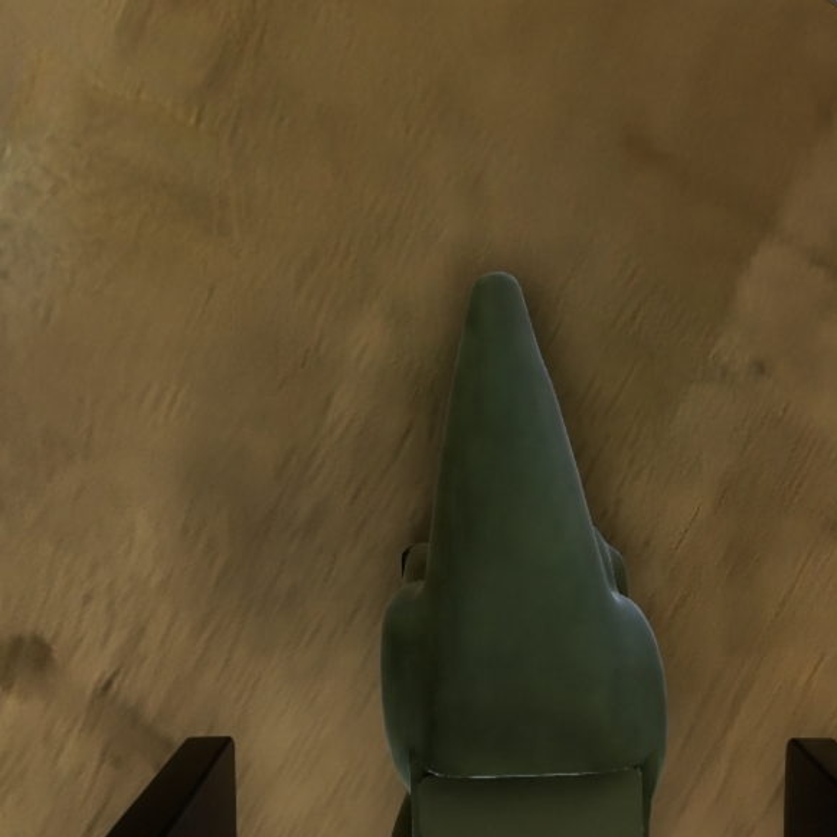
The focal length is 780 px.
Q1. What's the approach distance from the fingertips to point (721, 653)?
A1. About 21mm.

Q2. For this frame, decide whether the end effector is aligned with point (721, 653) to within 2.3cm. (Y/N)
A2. N.

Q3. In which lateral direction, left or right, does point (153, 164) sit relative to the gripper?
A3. Left for point (153, 164).

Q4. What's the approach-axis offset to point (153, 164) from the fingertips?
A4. Something like 19mm.

